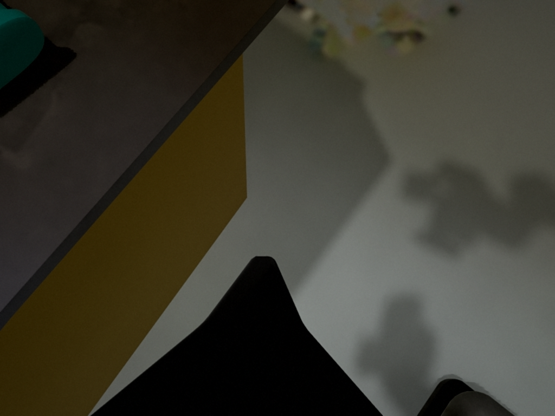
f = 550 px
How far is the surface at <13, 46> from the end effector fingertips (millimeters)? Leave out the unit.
188

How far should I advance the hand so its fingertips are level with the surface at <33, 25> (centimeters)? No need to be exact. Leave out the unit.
15

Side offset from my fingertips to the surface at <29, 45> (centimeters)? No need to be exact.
left by 11

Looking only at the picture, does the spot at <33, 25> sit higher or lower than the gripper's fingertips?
higher

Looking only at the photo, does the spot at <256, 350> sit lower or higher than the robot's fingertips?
lower

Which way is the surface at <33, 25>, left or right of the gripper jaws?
left

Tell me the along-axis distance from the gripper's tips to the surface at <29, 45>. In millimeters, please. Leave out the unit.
155

